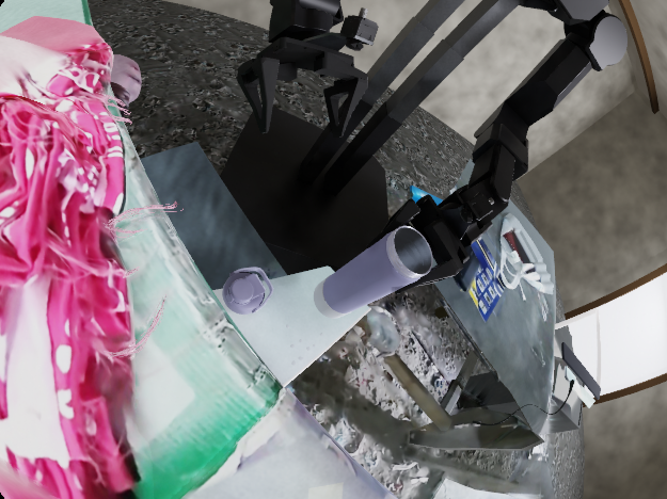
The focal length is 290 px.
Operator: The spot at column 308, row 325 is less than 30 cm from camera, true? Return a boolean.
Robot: false
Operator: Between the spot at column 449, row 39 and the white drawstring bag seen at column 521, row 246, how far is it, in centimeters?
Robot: 67.6
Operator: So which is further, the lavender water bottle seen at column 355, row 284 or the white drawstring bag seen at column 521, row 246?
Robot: white drawstring bag
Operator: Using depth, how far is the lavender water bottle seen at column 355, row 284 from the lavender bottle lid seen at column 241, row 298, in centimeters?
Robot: 17.7
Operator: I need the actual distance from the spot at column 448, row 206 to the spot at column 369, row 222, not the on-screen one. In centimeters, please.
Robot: 61.2
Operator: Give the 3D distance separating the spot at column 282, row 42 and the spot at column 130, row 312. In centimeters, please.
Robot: 27.2
